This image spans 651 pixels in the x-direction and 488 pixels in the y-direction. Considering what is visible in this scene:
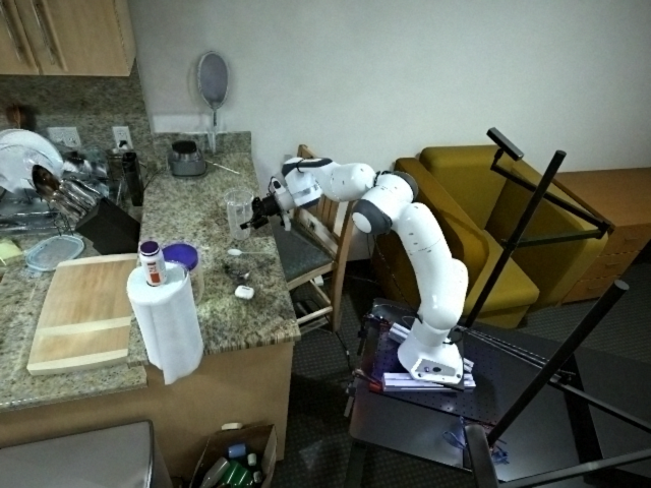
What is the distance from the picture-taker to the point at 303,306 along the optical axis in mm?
2580

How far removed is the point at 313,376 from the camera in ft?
7.224

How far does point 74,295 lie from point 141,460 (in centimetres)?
58.3

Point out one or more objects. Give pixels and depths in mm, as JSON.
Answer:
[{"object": "pale yellow-green block", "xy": [12, 255], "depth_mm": 1480}, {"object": "paper towel roll", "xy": [158, 318], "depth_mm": 948}, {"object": "knife block", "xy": [122, 239], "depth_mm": 1494}]

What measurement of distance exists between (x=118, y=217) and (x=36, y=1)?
0.711m

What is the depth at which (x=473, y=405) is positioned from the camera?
1333 millimetres

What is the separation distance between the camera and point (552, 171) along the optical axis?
3.723 ft

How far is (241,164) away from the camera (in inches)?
77.52

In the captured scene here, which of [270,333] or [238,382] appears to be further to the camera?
[238,382]

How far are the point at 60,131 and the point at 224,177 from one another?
2.380 feet

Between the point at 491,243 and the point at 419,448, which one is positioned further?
the point at 491,243

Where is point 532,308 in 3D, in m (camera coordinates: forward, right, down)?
(2.370, 1.226, 0.383)

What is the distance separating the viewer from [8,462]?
116.2 cm

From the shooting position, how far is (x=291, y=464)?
1.846 metres

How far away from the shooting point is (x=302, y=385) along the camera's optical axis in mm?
2153

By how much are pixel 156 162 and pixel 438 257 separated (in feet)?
4.751

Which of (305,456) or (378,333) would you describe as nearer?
(378,333)

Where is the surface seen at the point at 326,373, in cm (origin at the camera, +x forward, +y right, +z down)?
(222.4, 0.3, 72.1)
